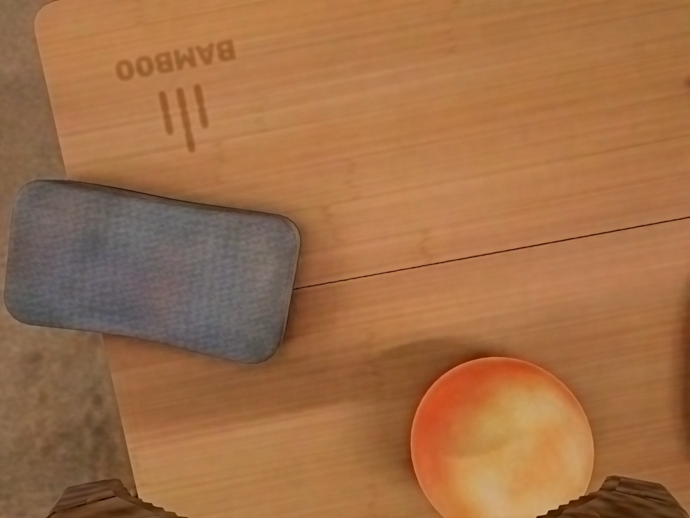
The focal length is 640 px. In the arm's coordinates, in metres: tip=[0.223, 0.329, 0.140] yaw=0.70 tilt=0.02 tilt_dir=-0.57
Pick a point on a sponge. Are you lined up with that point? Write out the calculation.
Sponge: pixel (60, 246)
Spot straight below the gripper: (356, 389)
Gap right in the picture ≈ -0.121 m
Gap up in the picture ≈ 0.068 m
Picture right, in the arm's axes = (cos(yaw), sin(yaw)) = (cos(0.70), sin(0.70)) = (0.765, 0.644)
Picture up, in the arm's axes = (-sin(yaw), cos(yaw)) = (-0.644, 0.765)
Move = gap right × picture right + gap up × picture up = -0.121 × (0.765, 0.644) + 0.068 × (-0.644, 0.765) = (-0.136, -0.026) m
Target = tip + move = (0.223, 0.329) + (-0.136, -0.026) = (0.087, 0.303) m
Distance to move = √((-0.136)² + (-0.026)²) = 0.138 m
Lined up (within 0.02 m)? 0.138 ≥ 0.02, so no
